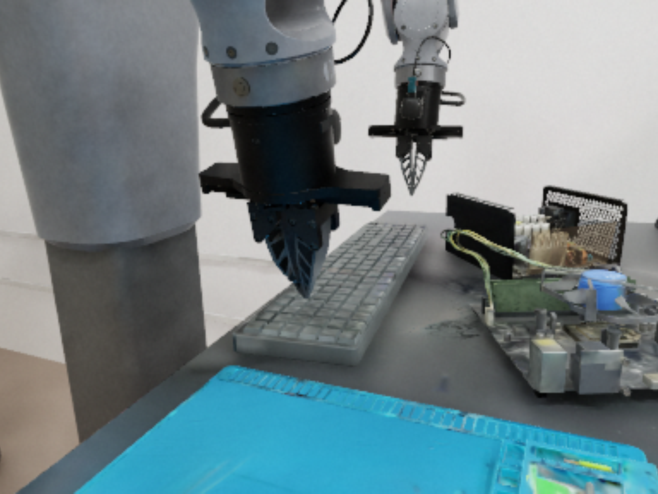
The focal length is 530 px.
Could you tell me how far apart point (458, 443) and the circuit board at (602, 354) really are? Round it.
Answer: 12 cm
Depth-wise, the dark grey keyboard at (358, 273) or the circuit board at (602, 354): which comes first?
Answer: The circuit board
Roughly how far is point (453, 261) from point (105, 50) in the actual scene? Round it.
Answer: 48 cm
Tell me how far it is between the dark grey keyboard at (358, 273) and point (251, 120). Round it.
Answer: 31 cm
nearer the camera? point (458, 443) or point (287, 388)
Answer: Point (458, 443)
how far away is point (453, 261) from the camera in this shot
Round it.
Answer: 71 cm
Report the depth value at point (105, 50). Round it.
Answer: 42 cm
